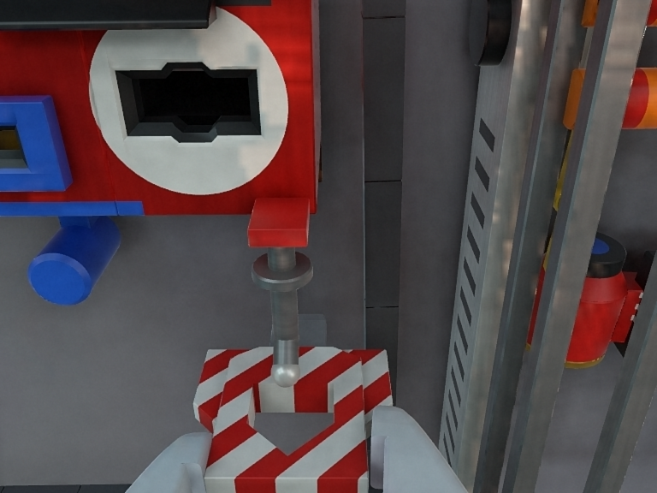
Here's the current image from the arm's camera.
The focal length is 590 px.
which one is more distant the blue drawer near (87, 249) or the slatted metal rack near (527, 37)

The blue drawer

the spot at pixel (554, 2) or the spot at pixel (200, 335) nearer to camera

The spot at pixel (554, 2)

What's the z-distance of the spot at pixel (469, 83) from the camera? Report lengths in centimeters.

12.1 cm

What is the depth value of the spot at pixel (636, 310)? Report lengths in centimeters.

12.8 cm

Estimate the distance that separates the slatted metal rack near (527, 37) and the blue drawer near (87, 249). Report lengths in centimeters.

8.8 cm

